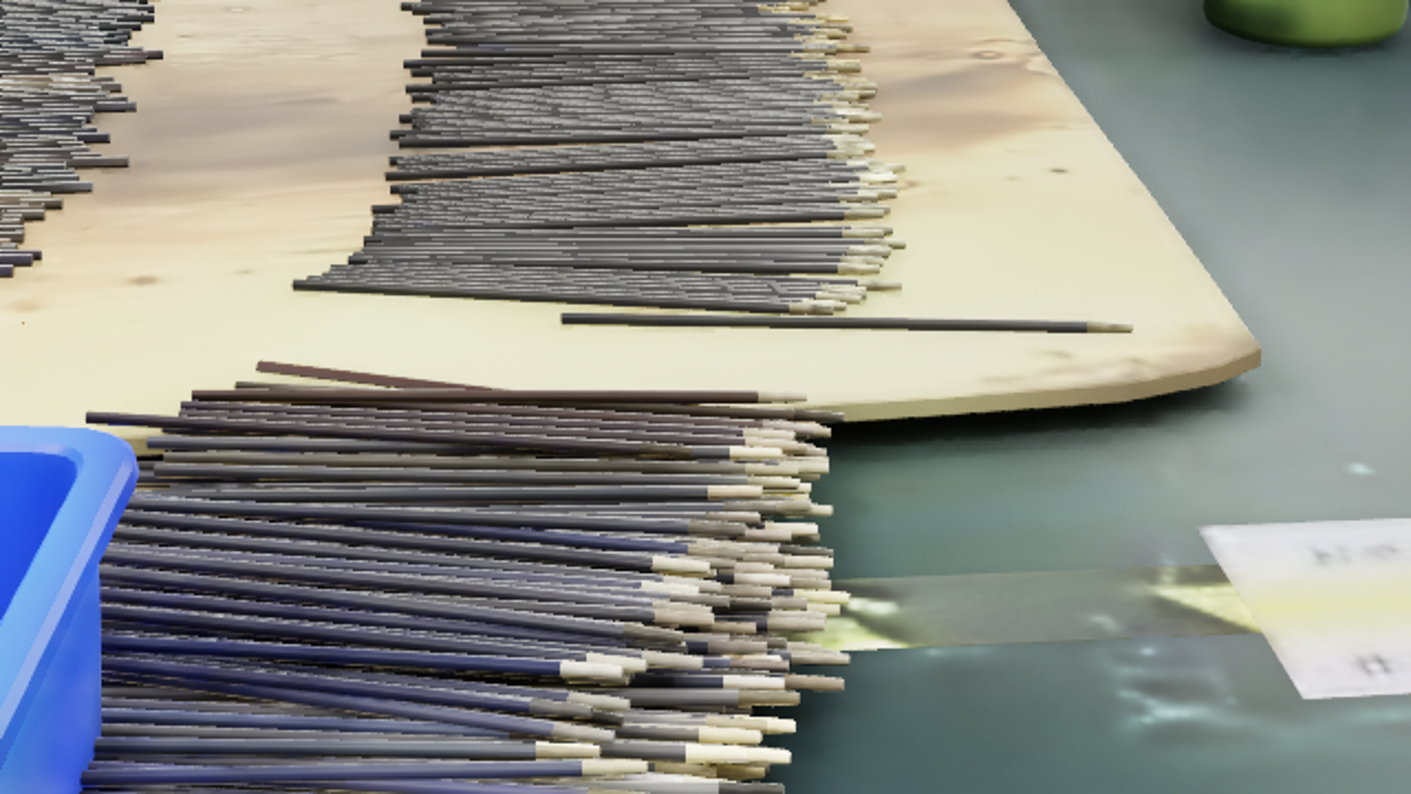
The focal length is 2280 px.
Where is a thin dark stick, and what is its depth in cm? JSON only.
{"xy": [1085, 323], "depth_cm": 52.6}
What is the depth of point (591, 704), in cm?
39.1
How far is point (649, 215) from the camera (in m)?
0.594
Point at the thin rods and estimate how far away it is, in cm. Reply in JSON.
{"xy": [9, 204], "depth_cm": 61.0}
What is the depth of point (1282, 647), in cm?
43.1
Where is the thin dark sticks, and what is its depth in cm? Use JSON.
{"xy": [554, 426], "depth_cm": 47.9}
